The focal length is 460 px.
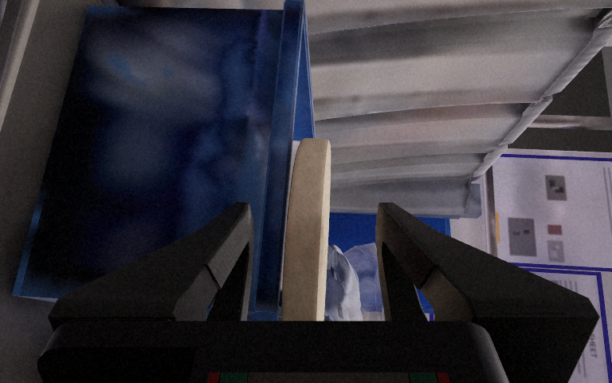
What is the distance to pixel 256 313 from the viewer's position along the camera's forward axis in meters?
0.160

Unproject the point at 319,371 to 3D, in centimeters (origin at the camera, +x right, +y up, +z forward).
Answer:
(0.2, -2.5, 6.5)

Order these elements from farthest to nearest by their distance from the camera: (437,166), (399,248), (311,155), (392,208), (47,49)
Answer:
(437,166) > (47,49) > (311,155) > (392,208) > (399,248)

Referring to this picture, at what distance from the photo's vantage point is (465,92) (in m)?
0.382

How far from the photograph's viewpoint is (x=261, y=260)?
165 mm

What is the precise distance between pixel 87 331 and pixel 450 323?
0.184ft

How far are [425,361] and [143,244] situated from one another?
136mm

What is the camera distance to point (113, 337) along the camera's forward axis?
70 mm

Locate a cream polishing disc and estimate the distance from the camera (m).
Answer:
(310, 295), 0.145 m

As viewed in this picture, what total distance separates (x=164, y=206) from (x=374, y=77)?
220mm

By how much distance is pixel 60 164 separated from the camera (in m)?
0.189

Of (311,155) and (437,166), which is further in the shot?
(437,166)

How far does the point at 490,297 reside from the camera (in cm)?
7.7

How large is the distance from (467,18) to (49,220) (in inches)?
10.88

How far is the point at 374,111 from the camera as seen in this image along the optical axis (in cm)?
40.3

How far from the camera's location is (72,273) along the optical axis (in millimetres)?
174

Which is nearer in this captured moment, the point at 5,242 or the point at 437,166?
the point at 5,242

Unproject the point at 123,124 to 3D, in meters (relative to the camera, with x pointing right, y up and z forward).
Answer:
(-0.076, 0.028, 0.194)
